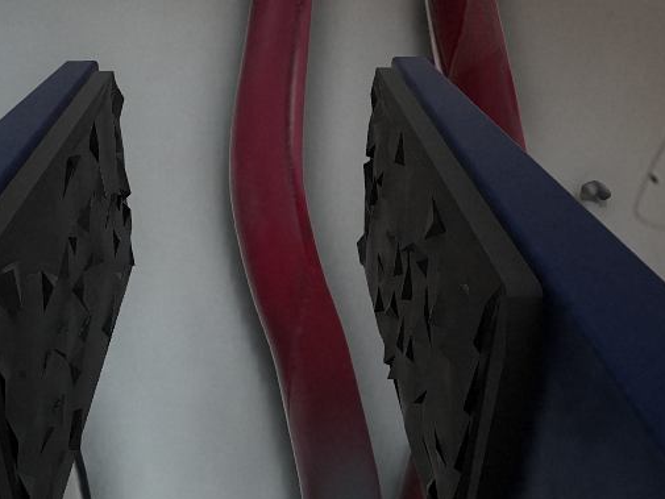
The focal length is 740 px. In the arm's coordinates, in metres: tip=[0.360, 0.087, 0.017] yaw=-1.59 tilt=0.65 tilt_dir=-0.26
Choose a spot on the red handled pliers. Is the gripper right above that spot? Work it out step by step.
Red handled pliers: at (278, 95)
Spot straight below the gripper: (198, 246)
Gap right in the image ≈ 0.013 m
Gap up in the image ≈ 0.027 m
Image right, in the arm's axes = (cos(yaw), sin(yaw)) = (cos(-1.59), sin(-1.59)) = (-0.019, -1.000)
Image up, in the arm's axes = (-sin(yaw), cos(yaw)) = (1.000, -0.019)
Move = gap right * image right + gap up * image up = 0.013 * (-0.019, -1.000) + 0.027 * (1.000, -0.019) = (0.027, -0.014) m
New position = tip + move = (0.360, 0.087) + (0.027, -0.014) = (0.387, 0.073) m
Length of the move = sqrt(0.027^2 + (-0.014)^2) = 0.030 m
Lined up (within 0.02 m)? 0.030 >= 0.02, so no
